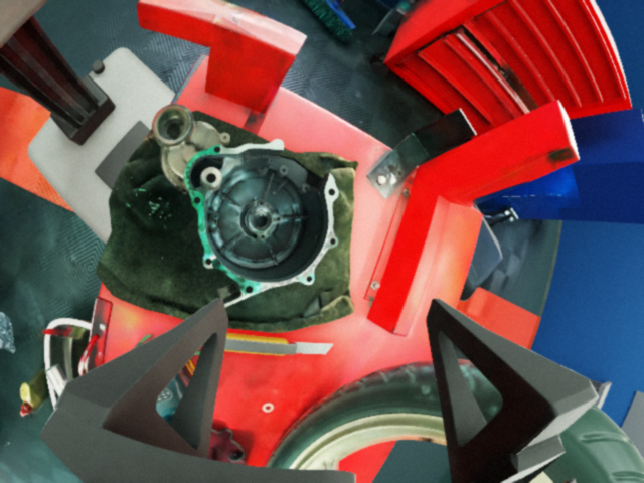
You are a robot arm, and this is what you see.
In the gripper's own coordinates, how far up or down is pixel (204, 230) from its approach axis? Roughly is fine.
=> The gripper's vertical error to pixel (204, 230), expressed in its own frame, is 4 centimeters down.
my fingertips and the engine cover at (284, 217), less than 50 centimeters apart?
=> Yes.
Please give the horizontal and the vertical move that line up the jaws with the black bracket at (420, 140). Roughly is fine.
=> It needs 17 centimeters to the right and 1 centimeter up.
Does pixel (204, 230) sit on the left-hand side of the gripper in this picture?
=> Yes.
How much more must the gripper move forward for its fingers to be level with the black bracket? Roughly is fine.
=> Approximately 40 centimeters.
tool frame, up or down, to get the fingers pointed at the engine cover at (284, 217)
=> To aim directly at the engine cover at (284, 217), the end effector must shift, in its own frame, down.
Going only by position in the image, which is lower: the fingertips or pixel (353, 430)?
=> In the image, pixel (353, 430) appears lower than the fingertips.
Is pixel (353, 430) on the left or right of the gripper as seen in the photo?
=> Should be right.
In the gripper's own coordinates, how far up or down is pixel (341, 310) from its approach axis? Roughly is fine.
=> The gripper's vertical error to pixel (341, 310), expressed in its own frame, is 21 centimeters down.
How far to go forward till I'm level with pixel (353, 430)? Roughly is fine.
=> Close to 6 centimeters.
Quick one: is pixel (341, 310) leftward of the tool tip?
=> No.
